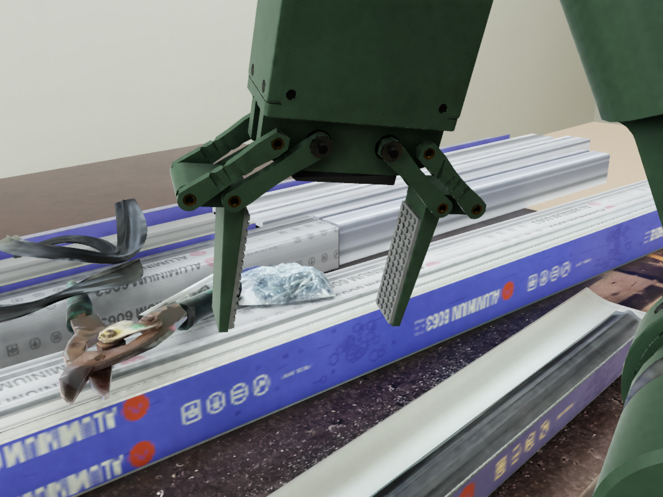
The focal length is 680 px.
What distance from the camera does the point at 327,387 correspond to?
0.568 m

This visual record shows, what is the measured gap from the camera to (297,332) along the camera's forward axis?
1.856 ft

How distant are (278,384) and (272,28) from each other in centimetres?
32.6

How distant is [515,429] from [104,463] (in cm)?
28.4

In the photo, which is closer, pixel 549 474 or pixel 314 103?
pixel 314 103

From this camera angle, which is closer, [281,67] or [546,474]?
[281,67]

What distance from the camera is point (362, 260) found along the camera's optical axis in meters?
0.852

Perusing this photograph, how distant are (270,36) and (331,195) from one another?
2.214 ft

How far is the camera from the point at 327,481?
1.419 feet

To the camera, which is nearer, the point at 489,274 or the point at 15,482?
the point at 15,482

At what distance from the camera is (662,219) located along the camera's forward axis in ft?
0.770

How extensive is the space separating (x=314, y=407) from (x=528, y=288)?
11.40 inches

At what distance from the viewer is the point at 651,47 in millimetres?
196

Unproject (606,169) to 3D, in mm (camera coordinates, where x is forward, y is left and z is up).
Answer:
(1182, -481, 137)

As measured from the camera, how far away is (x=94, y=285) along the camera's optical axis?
0.573 metres

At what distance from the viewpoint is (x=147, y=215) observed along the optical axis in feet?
2.800

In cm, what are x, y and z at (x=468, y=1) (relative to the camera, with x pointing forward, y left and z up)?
(28.5, -5.8, 10.4)

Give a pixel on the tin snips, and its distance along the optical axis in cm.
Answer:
(116,350), 46.2 cm
